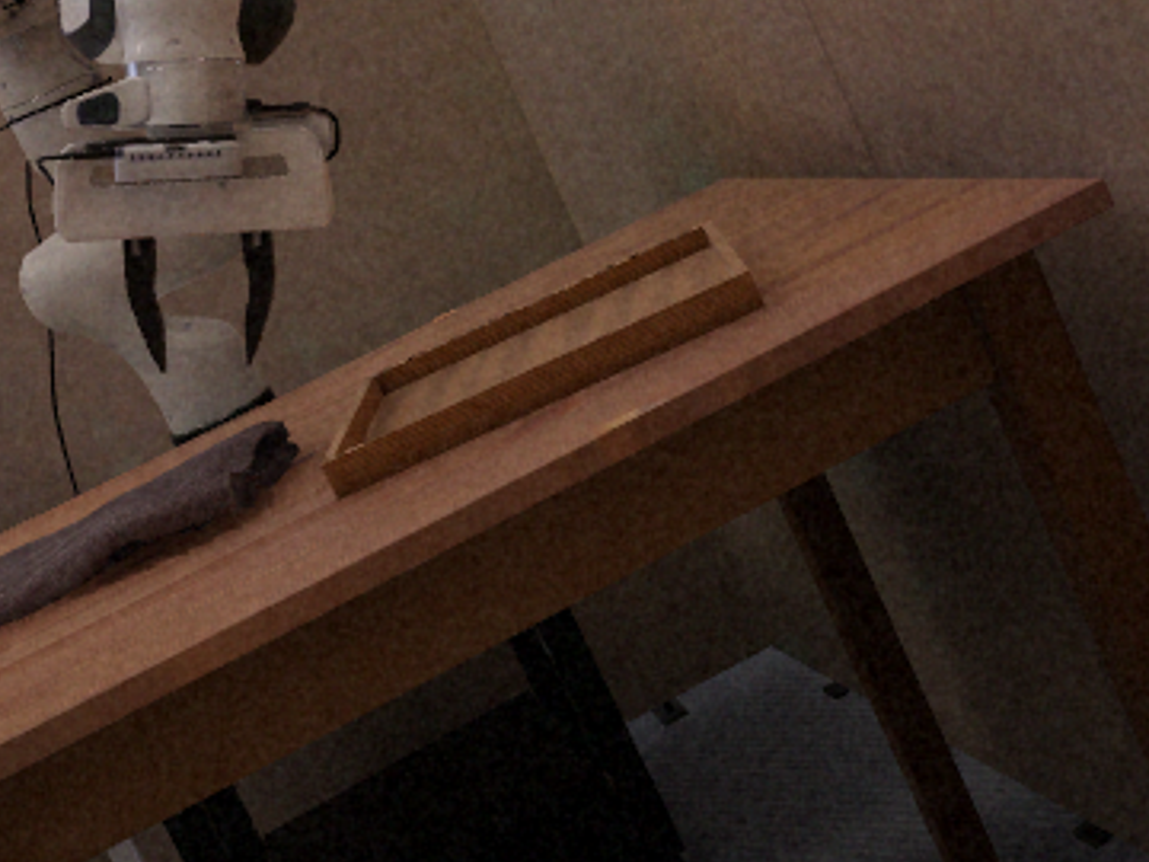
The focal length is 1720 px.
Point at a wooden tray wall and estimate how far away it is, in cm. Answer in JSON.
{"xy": [454, 423], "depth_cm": 106.2}
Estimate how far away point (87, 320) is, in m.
1.789
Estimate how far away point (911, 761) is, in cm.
170.8
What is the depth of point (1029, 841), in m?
1.750
